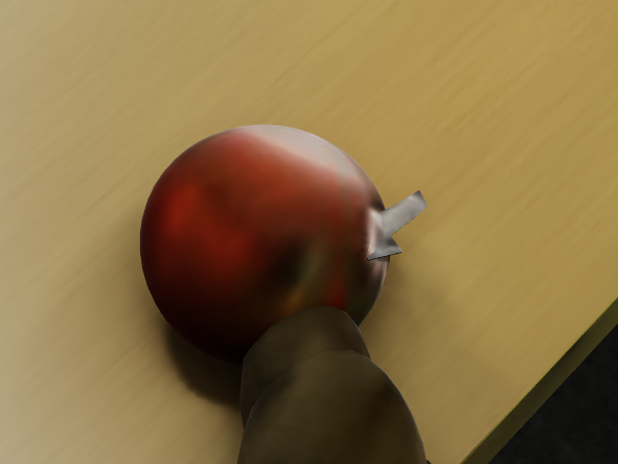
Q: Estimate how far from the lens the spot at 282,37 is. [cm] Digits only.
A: 86.7
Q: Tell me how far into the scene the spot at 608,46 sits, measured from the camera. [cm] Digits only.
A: 86.8
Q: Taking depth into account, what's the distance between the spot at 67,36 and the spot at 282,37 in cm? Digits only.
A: 9.4
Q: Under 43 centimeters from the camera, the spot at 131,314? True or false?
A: False
